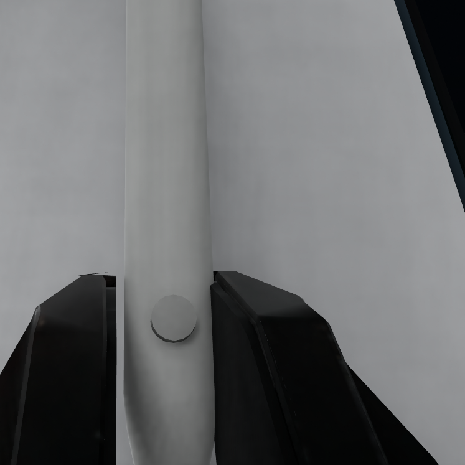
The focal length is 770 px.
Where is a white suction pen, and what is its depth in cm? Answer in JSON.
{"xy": [160, 53], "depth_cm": 11.1}
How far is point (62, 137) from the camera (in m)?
0.162
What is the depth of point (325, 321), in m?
0.076
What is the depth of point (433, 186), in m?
0.158
